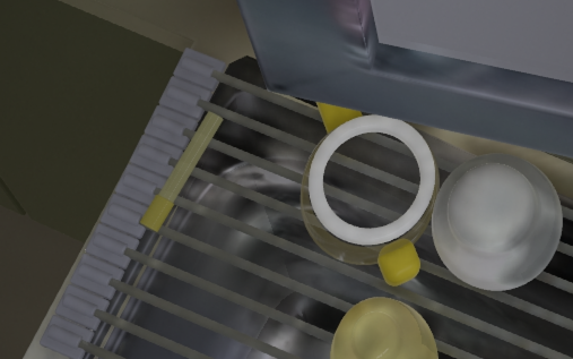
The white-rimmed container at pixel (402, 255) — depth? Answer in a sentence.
Relative to the camera, the white-rimmed container at pixel (402, 255) sits at a depth of 1.18 m.
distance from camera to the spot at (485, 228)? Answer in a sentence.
The distance from the camera to the spot at (485, 228) is 1.15 m.
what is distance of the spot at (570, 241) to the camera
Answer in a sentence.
Seen from the camera, the spot at (570, 241) lies at a depth of 1.21 m.
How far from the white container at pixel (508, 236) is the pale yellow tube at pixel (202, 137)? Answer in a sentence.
Going straight from the pale yellow tube at pixel (202, 137) to the white container at pixel (508, 236) covers 0.20 m.
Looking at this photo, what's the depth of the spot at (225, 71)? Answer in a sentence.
From where the picture was taken, the spot at (225, 71) is about 1.27 m away.
